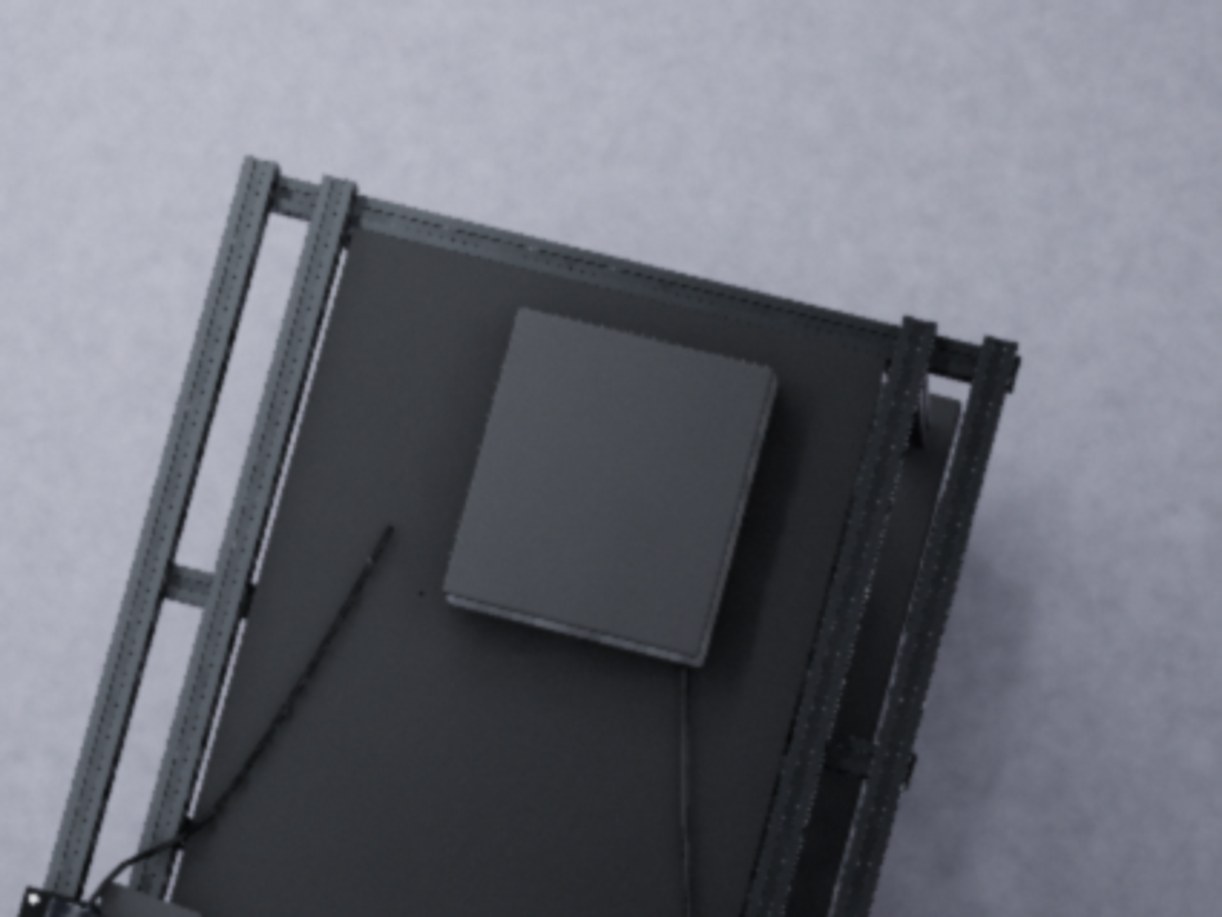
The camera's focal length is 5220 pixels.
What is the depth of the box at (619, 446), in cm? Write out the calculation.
True size ≈ 26.7 cm
Opposite edges: (570, 634), (649, 336)
Apparent size = √((649 − 570)² + (634 − 336)²) = 308 px
Depth = focal length × true size ÷ apparent size = 5220 × 26.7 ÷ 308 = 452.5 cm
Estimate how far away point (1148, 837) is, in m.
5.18
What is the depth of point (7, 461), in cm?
537.1
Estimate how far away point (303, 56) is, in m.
5.38
